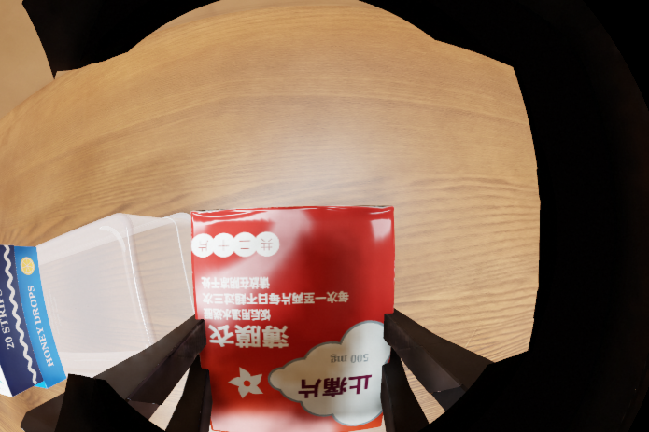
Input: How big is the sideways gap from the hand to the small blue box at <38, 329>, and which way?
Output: My estimate is 0.197 meters left.
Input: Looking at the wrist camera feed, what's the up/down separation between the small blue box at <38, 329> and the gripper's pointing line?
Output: Move 0.043 meters down.
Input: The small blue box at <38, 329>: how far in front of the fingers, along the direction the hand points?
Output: 0.011 meters from the fingertips.
